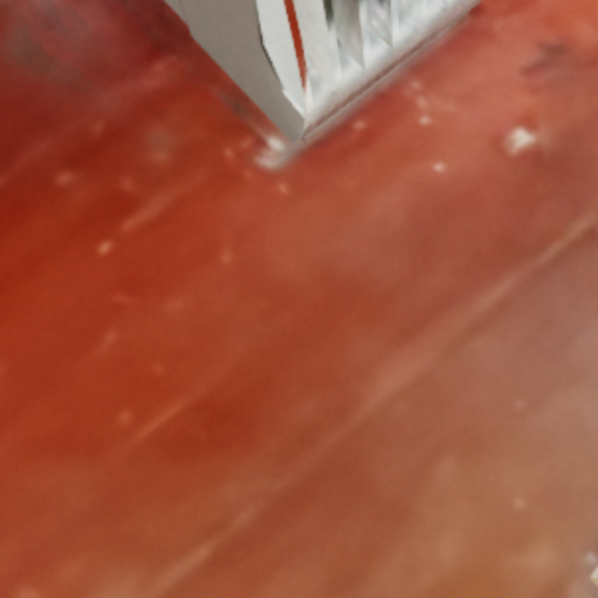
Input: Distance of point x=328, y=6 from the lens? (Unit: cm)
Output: 23.0 cm or so.
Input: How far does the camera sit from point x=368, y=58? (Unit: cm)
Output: About 25.7 cm.
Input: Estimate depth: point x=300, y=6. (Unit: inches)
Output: Close to 9.5 in.
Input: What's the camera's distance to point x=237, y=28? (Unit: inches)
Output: About 10.1 in from the camera.
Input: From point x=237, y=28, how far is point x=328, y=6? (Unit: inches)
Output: About 1.4 in, straight-line.
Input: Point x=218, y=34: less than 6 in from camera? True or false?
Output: False
